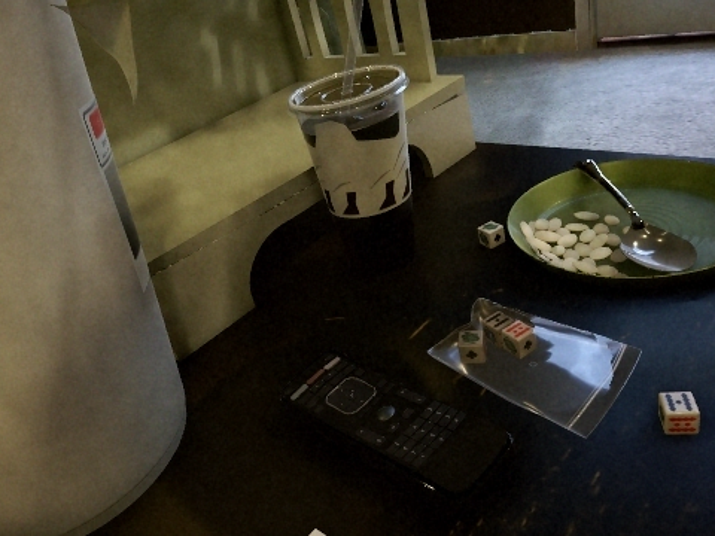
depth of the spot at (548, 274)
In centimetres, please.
46.8
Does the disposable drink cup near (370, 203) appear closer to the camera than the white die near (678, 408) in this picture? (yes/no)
No.
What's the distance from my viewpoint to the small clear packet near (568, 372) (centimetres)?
35.9
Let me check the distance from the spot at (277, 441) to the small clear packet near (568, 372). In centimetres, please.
18.1
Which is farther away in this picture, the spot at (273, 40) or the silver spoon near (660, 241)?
spot at (273, 40)
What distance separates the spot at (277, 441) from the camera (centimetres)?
38.4
